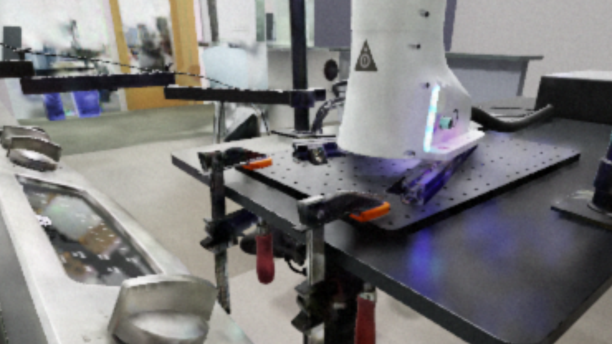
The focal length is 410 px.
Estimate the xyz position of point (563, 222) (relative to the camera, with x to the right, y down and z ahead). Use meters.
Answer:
(0.272, 0.054, 0.414)

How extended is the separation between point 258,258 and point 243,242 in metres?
0.090

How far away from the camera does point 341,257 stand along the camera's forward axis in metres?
0.364

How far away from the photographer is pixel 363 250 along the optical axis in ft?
1.188

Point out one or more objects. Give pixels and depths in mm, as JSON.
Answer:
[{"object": "stove knob", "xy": [141, 313], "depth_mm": 210}]

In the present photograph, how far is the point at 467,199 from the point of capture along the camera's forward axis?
17.52 inches

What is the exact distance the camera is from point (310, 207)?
355 millimetres

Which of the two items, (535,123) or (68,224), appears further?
(535,123)

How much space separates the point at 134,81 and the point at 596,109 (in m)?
0.980

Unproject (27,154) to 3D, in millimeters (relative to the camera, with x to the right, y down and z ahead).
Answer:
(-336, -18, 518)

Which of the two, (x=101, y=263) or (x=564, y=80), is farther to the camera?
(x=564, y=80)

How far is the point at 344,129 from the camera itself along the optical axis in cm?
53.1

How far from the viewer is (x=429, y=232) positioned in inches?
15.56

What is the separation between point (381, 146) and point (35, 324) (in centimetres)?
37.9

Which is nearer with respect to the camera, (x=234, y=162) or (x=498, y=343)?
(x=498, y=343)

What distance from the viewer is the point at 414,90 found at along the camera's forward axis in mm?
474

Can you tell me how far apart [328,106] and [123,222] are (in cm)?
40.8

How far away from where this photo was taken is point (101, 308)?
0.779 feet
